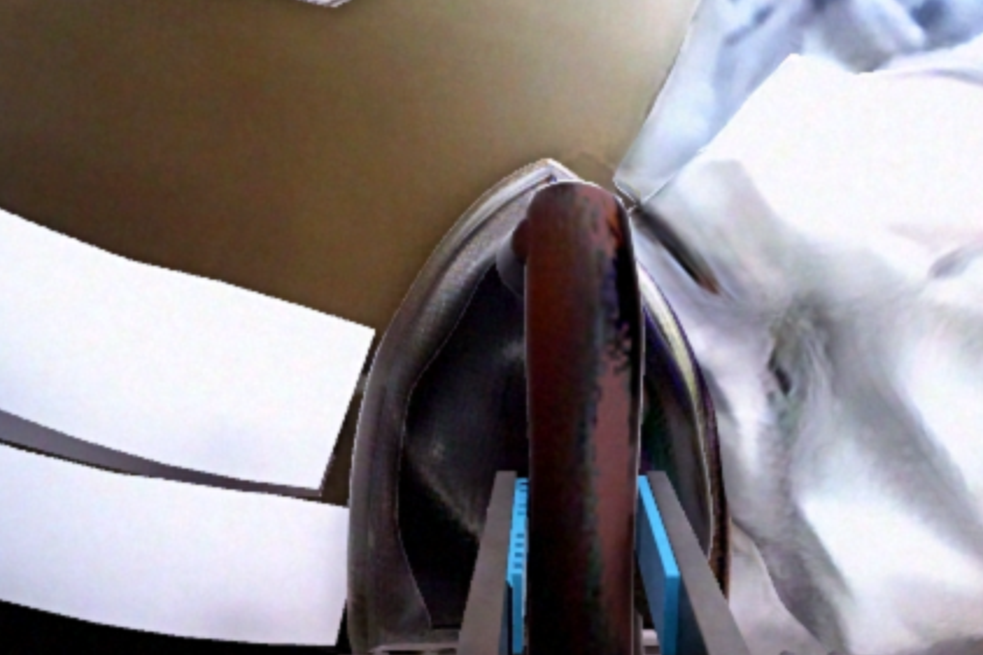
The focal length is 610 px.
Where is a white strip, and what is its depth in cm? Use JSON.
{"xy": [8, 516], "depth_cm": 27.6}
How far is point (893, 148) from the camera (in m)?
0.227
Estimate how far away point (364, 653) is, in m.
0.238
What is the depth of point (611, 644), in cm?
15.7
